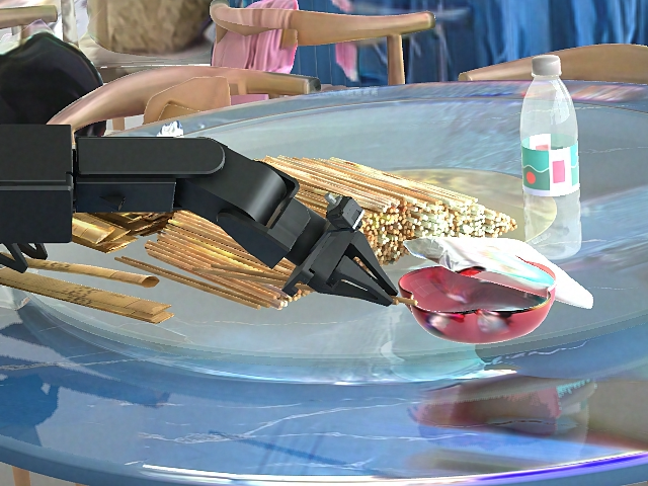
The surface at <257, 61> further away than the long yellow-brown packet at <56, 264>? Return a boolean.
True
distance from the white flat packet at <487, 260> to the clear water bottle at <540, 116>? I need it in cm. Tell me briefly.
Approximately 22 centimeters.
dist the long yellow-brown packet at <56, 264> to the surface at <408, 307>? I need it in cm. Tell me briefly.
43 centimeters
